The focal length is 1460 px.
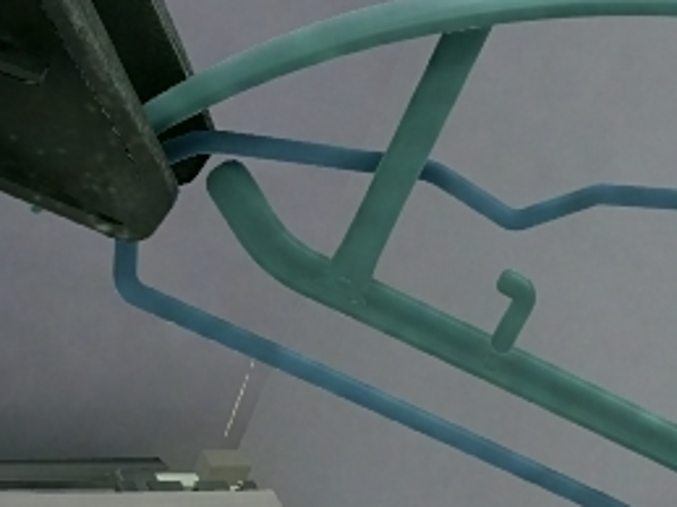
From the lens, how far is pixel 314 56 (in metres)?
0.264

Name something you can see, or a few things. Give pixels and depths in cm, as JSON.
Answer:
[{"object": "blue hanger", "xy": [534, 469], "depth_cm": 30.1}]

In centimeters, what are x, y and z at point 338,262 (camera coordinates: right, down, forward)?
(0.0, 0.2, 28.6)

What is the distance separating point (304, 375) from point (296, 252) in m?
0.025

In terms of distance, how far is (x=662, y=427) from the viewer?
0.941ft

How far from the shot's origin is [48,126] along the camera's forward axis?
266mm

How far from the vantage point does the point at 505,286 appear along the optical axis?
0.282m

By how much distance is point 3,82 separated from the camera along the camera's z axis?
10.38 inches

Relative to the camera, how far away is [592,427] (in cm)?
28.9

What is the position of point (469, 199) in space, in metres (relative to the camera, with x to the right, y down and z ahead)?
(0.025, -0.010, 0.285)

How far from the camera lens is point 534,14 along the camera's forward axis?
25.6 centimetres

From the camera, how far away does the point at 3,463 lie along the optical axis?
2.845 ft
